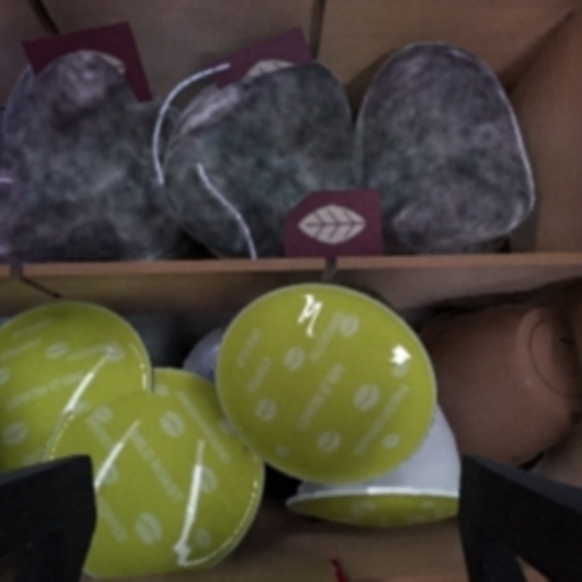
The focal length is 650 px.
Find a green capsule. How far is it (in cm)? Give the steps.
Location: (324, 368)
Endpoints: (216, 382), (436, 382)
Apparent size = 436 - 216 = 220 px
Real size ~ 5.3 cm
Distance = focal length * real size / apparent size = 650 * 5.3 / 220 = 15.7 cm
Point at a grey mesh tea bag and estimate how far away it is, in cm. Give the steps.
Location: (225, 186)
Endpoints: (165, 200), (353, 136)
Apparent size = sqrt((353 - 165)**2 + (200 - 136)**2) = 199 px
Real size ~ 5.4 cm
Distance = focal length * real size / apparent size = 650 * 5.4 / 199 = 17.6 cm
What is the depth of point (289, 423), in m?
0.15
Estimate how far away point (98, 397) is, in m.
0.16
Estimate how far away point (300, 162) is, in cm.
17.3
